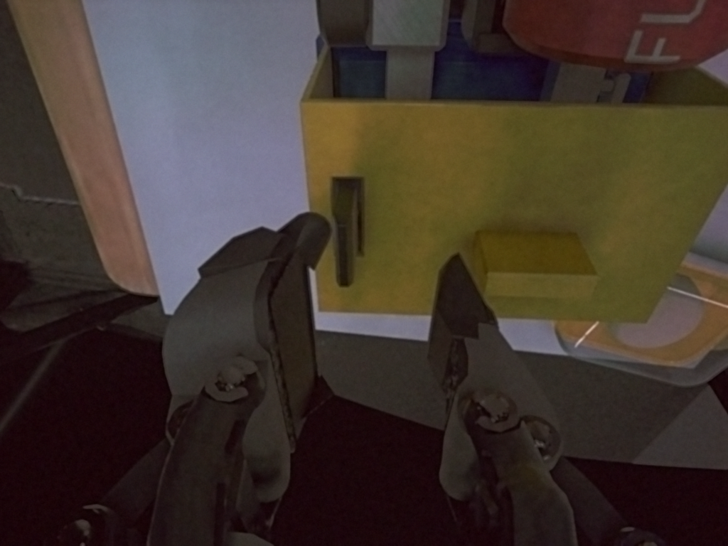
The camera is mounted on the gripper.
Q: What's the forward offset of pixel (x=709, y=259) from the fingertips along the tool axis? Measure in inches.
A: 7
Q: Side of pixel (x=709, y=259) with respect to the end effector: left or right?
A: right
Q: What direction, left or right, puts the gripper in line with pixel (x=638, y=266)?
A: right
